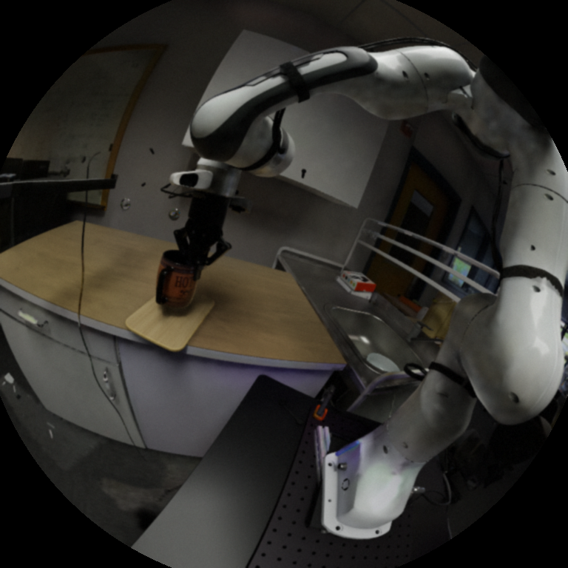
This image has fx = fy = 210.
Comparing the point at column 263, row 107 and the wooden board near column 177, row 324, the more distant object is the wooden board near column 177, row 324.
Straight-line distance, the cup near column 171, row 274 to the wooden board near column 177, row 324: 12.0 cm.
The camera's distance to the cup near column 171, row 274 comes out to 37.9 cm.
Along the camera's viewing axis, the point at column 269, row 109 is 18.2 cm out.
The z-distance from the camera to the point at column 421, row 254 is 93.8 cm.
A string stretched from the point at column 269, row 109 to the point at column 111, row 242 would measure 84.3 cm.
